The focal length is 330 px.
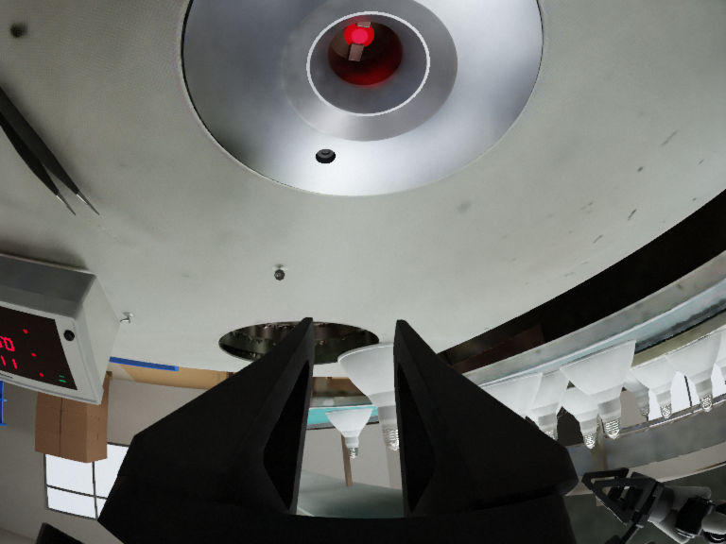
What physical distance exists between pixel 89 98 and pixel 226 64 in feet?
0.180

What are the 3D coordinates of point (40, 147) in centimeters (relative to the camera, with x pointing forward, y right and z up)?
(7.7, -13.0, 5.0)

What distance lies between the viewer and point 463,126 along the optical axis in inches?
4.36

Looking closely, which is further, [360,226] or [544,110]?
[360,226]

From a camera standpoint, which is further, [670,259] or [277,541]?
[670,259]

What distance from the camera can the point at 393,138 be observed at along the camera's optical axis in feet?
0.377

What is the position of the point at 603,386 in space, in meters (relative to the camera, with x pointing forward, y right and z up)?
(0.319, 0.308, -0.147)

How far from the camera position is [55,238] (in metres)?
0.132

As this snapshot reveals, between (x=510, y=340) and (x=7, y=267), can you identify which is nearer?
(x=7, y=267)

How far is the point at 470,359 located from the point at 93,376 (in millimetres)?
537

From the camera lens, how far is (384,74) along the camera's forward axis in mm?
110

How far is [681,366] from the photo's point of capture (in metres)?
0.332

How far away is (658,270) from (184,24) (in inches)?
29.85

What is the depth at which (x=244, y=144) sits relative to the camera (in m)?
0.109

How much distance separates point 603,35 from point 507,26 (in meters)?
0.041

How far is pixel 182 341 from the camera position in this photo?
0.306 metres

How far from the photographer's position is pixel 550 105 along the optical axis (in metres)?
0.101
